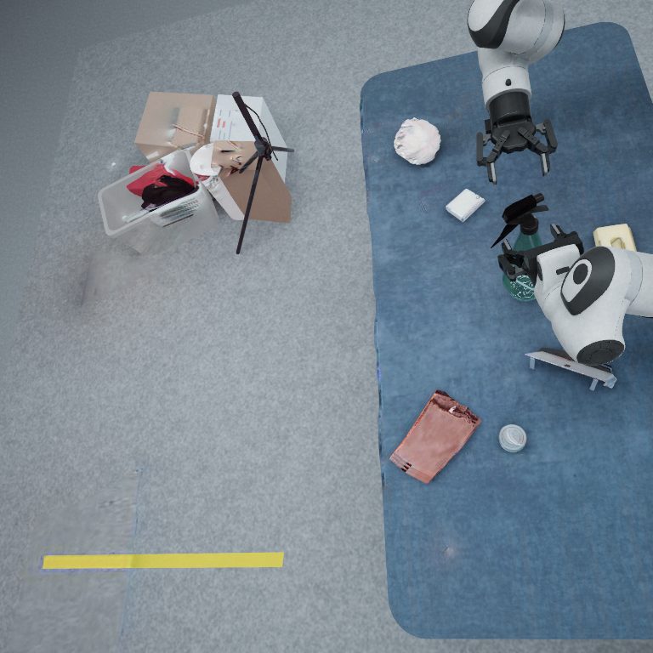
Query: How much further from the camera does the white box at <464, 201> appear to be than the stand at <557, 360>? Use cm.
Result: 23 centimetres
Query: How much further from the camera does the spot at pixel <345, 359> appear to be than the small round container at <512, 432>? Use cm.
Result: 100 centimetres
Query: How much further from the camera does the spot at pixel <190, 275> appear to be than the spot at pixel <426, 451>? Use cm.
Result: 133 centimetres
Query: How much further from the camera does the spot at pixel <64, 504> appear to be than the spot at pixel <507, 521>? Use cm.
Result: 112 centimetres
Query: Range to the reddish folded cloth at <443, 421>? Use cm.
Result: 120 centimetres
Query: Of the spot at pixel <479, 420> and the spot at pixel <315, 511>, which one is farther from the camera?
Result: the spot at pixel <315, 511>
